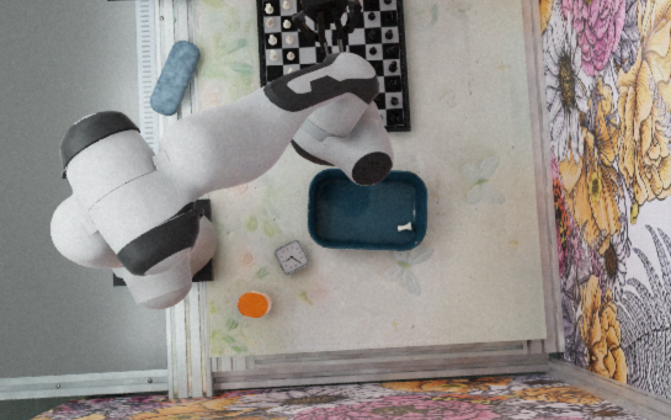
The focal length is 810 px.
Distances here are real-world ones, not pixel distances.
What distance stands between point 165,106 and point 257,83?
7.89 inches

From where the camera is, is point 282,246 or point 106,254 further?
point 282,246

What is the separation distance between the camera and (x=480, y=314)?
5.569ft

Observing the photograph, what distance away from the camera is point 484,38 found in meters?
1.740

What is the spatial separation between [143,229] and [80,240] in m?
0.121

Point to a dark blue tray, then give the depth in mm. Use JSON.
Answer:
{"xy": [404, 193], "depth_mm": 1711}

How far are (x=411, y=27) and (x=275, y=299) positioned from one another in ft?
2.131

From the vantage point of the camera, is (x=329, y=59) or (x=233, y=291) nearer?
(x=329, y=59)

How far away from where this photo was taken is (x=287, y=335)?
169.2 cm

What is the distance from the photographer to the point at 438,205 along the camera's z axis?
1.714 metres

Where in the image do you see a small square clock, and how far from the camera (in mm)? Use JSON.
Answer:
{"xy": [292, 259], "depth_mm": 1680}

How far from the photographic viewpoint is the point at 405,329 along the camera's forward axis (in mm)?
1694

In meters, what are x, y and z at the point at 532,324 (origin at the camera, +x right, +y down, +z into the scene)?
(0.412, 0.239, 1.696)

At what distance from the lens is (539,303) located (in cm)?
170.0

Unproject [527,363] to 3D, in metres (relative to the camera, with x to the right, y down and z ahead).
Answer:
(0.411, 0.329, 1.736)

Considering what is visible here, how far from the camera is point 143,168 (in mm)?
997

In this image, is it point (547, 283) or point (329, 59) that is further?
point (547, 283)

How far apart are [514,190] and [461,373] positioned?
0.405 meters

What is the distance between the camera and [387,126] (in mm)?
1708

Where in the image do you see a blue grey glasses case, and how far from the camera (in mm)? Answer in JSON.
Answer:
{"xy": [174, 80], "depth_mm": 1690}
